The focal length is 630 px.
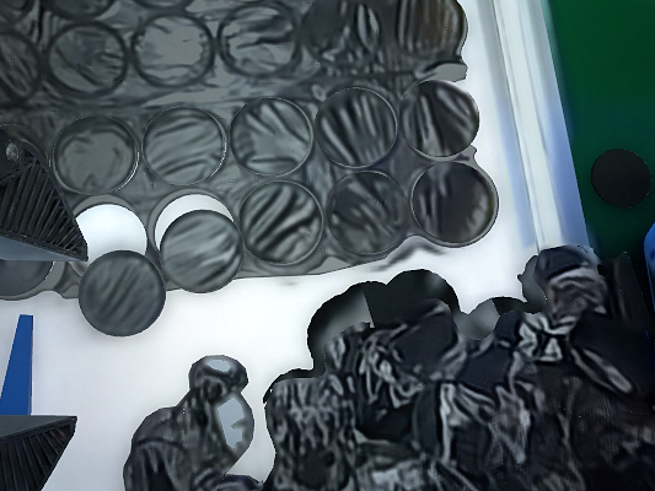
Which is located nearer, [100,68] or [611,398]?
[611,398]

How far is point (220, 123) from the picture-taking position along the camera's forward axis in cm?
29.9

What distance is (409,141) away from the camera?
30.2 cm

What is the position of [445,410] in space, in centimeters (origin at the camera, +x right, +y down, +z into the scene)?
(5.1, 7.2, 27.5)

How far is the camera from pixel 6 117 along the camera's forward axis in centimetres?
29.2

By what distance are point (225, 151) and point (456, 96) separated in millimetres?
115

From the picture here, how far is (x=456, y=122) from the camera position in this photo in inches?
12.03

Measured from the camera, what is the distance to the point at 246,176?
0.29m

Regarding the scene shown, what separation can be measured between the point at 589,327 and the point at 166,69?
0.761ft

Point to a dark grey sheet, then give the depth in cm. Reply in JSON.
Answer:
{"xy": [26, 79], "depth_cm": 29.6}

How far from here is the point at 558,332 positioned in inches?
11.44

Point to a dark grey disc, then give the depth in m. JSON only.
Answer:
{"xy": [105, 300], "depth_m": 0.280}

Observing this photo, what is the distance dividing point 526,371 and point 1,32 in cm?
29.4

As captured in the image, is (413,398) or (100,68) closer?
(413,398)

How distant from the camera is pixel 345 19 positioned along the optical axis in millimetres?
311

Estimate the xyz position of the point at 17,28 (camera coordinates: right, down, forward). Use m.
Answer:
(-0.151, -0.106, 0.300)

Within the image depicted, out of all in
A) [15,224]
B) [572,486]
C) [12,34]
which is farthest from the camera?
[12,34]

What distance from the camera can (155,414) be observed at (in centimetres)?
27.6

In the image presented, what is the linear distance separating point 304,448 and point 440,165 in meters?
0.15
